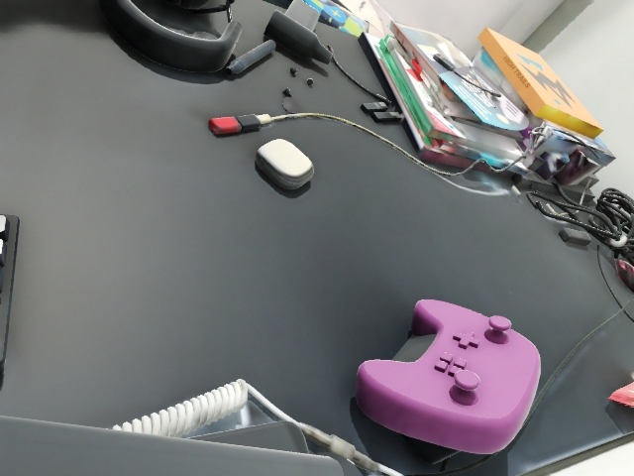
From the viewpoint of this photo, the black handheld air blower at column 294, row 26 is 673 mm away.
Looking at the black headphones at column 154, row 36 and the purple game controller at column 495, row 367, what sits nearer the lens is the purple game controller.
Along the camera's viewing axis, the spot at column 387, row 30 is 1416 mm out.
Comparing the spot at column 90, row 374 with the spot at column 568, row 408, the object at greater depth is the spot at column 568, row 408.
